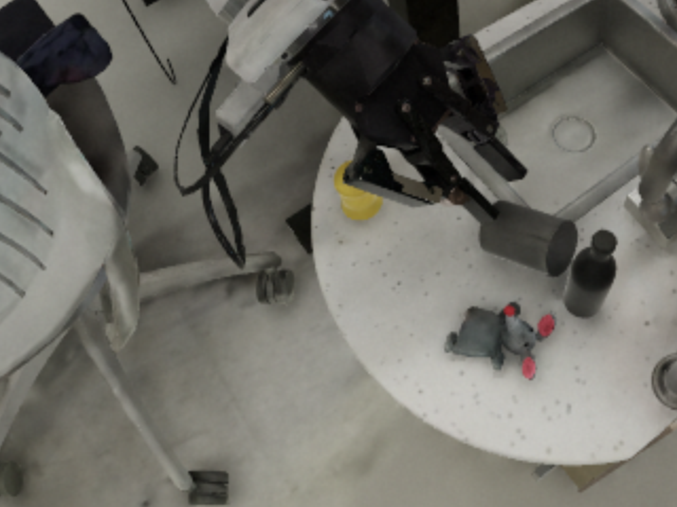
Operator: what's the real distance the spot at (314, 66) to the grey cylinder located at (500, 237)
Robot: 18.9 cm.
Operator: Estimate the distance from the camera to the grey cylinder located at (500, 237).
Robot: 51.4 cm.
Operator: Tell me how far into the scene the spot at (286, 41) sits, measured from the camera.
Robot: 37.3 cm.
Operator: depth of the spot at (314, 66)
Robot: 43.2 cm.
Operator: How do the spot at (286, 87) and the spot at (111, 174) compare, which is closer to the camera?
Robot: The spot at (286, 87).
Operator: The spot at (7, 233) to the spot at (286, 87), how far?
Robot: 38.9 cm.
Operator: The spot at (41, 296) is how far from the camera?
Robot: 72.6 cm.
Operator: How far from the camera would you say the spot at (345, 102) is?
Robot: 44.4 cm.
